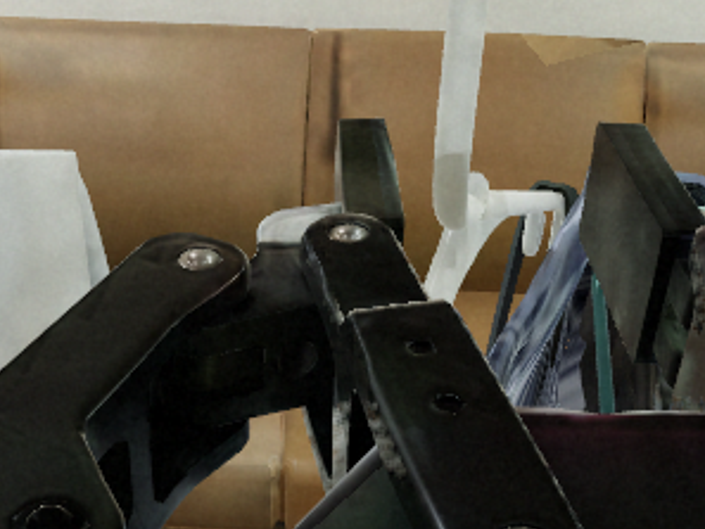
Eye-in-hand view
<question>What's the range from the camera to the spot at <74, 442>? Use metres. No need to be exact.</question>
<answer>About 0.1 m.</answer>
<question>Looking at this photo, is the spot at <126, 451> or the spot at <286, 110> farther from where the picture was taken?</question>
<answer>The spot at <286, 110>.</answer>
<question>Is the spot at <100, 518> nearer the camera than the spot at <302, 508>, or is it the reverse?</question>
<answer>The spot at <100, 518>.</answer>
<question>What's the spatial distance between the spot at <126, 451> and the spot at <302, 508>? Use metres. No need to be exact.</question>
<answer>About 1.4 m.</answer>
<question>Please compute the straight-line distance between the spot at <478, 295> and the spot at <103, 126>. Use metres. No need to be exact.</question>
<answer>About 0.7 m.</answer>
